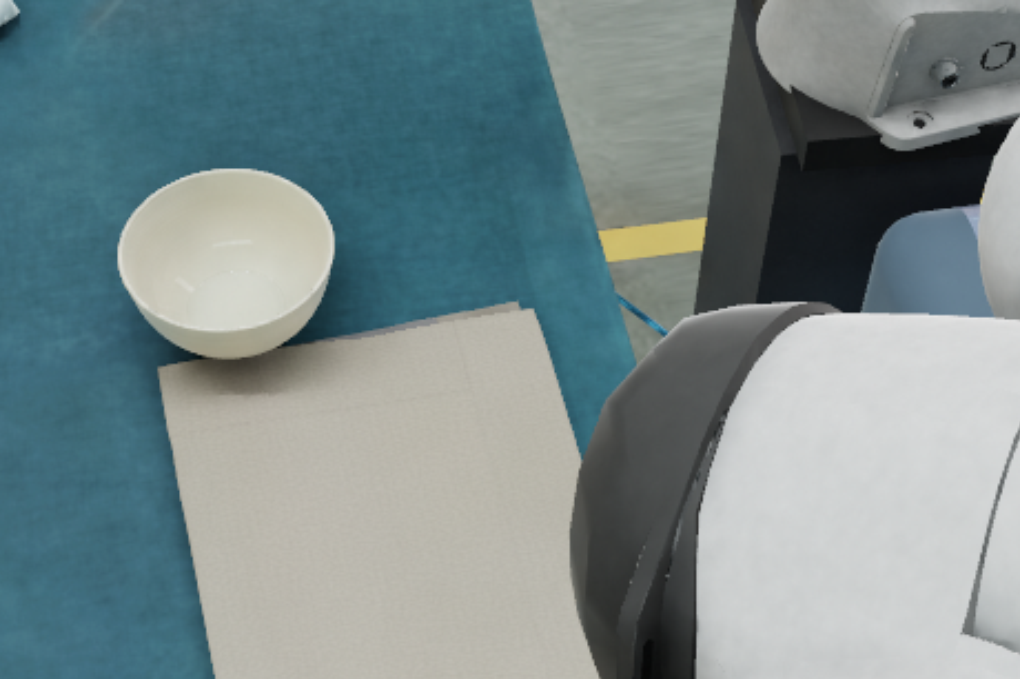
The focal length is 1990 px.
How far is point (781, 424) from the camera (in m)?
0.412
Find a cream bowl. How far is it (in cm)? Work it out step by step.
Pixel: (229, 265)
Edges: (122, 235), (325, 286)
Apparent span = √((325 - 122)² + (286 - 235)²) = 209 px
Actual span ≈ 11.9 cm
Distance from the camera = focal length · actual span / apparent span = 1990 · 11.9 / 209 = 113.3 cm
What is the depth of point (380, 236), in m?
1.170
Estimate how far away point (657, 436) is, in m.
0.424
